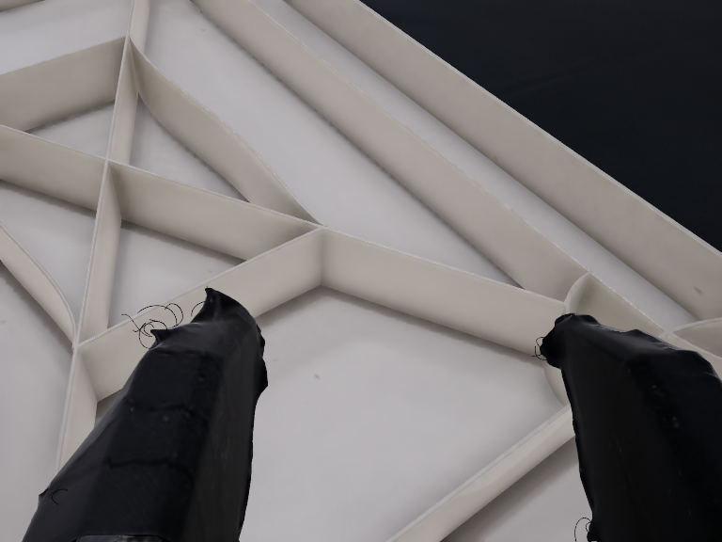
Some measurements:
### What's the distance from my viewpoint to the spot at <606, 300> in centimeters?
31.9 centimeters

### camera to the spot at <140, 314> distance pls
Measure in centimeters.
28.8 centimeters

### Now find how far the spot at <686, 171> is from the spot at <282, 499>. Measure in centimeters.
30.0 centimeters

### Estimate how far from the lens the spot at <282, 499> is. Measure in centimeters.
28.1 centimeters

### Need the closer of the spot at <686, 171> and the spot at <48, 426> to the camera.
the spot at <48, 426>

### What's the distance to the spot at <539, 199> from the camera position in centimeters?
40.4 centimeters

